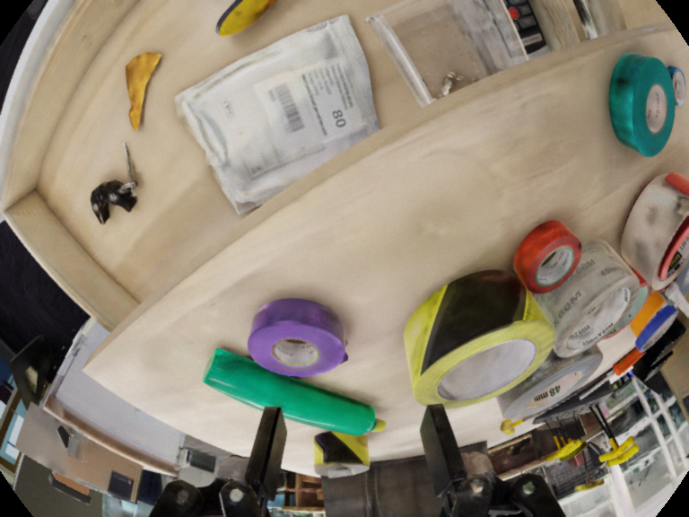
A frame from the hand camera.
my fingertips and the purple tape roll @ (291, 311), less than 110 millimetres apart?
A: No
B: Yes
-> B
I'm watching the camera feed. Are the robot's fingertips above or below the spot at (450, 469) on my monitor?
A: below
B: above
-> B
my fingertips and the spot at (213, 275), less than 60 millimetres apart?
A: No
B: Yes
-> A
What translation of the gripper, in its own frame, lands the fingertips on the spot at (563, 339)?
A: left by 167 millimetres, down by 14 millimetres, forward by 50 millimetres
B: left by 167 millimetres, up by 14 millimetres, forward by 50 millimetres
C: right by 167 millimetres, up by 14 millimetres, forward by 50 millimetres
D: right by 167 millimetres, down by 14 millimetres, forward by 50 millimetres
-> D
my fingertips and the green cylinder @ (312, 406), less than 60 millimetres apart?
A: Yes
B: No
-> B
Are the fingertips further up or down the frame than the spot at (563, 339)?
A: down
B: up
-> A
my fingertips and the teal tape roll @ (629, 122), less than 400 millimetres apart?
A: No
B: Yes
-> B
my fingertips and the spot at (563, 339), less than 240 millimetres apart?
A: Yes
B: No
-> A
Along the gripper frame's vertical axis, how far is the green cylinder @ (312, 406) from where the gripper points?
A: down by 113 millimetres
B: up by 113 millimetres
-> A
